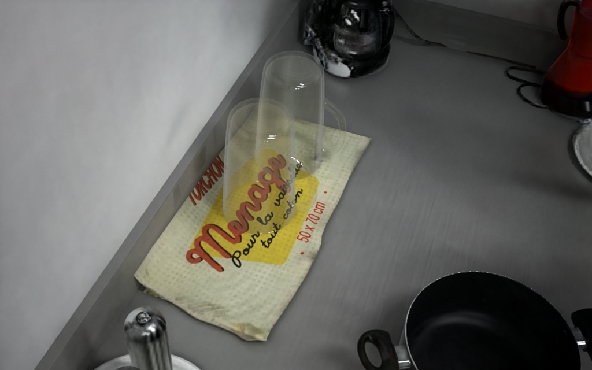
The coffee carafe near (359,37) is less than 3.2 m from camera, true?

Yep

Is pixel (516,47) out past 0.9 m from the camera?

Yep

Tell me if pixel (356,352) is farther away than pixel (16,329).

Yep

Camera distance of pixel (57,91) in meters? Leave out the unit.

0.8

